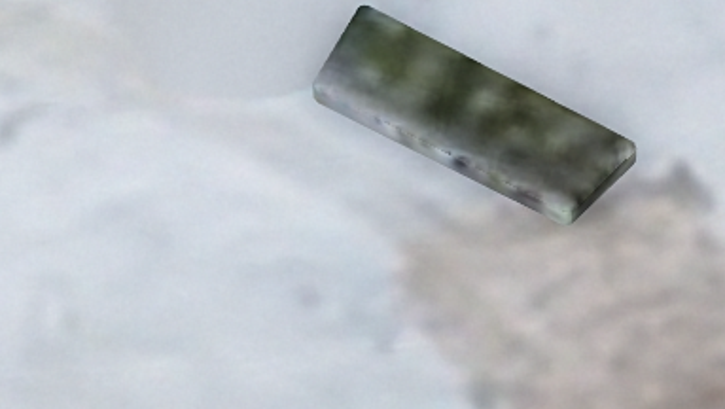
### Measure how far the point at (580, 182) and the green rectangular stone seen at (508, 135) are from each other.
9mm

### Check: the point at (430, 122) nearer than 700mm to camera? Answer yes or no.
Yes

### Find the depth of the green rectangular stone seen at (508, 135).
429mm

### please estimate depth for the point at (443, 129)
430mm

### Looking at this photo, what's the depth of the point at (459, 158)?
429mm

